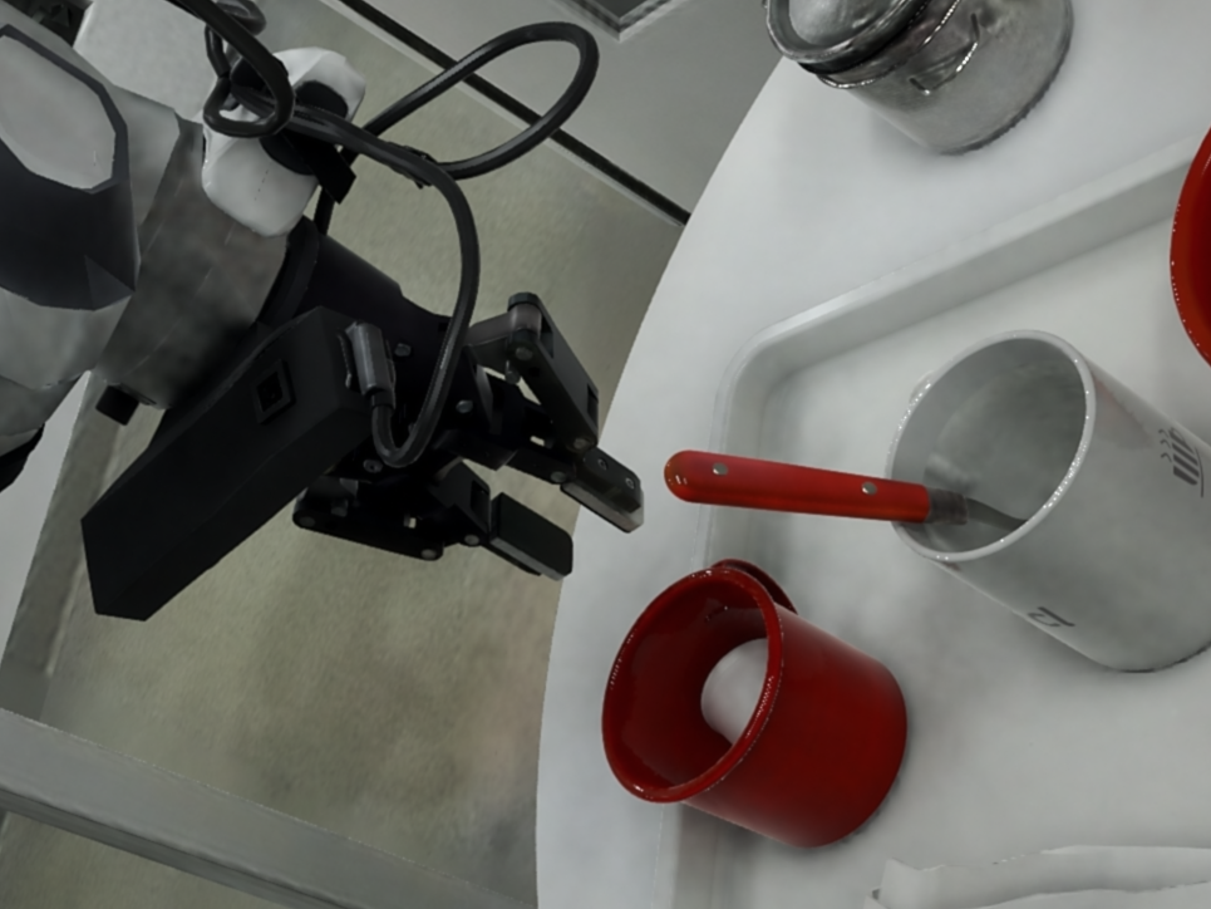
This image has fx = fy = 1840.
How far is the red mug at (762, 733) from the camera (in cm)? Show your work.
Physical span ≈ 11.3 cm
Opposite edges: (630, 630), (870, 817)
Apparent span = √((870 − 630)² + (817 − 630)²) = 304 px
Depth = focal length × physical span / apparent span = 1840 × 11.3 / 304 = 68.4 cm
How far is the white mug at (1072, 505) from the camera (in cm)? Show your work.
Physical span ≈ 7.9 cm
Opposite edges: (1009, 609), (1140, 395)
Apparent span = √((1140 − 1009)² + (609 − 395)²) = 251 px
Depth = focal length × physical span / apparent span = 1840 × 7.9 / 251 = 57.9 cm
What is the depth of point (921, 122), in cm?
79.4
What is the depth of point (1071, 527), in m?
0.56
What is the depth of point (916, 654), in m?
0.70
